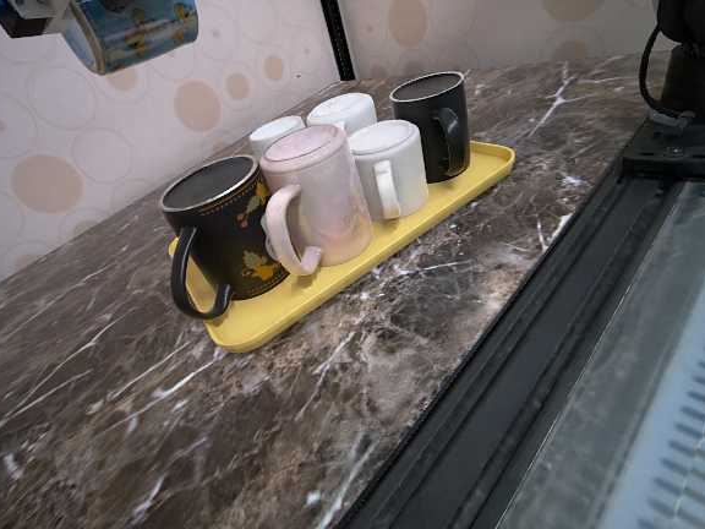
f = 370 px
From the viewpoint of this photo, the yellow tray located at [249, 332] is 0.33 metres away.
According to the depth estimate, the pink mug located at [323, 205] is 0.33 metres from the camera.
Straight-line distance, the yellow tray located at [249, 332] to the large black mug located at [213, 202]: 0.12 metres.
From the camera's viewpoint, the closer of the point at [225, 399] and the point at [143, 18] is the point at [225, 399].
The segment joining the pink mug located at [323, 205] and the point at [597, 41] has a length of 0.64 metres.
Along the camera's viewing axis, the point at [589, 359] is 0.24 metres out.
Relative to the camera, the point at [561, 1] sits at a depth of 0.66 metres.
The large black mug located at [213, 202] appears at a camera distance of 0.30 metres.
